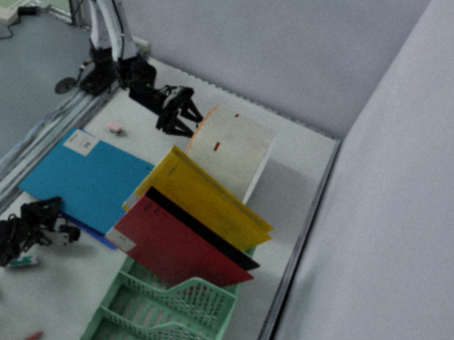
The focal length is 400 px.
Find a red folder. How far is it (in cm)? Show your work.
Position in the image: (178, 244)
Opposite edges: (127, 211), (228, 285)
Apparent size = sqrt((228 - 127)^2 + (285 - 211)^2) = 125 px
Actual size ≈ 23.4 cm
Distance = focal length * actual size / apparent size = 400 * 23.4 / 125 = 74.9 cm
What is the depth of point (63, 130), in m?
1.23
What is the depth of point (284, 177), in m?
1.19
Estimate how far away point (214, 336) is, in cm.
89.8
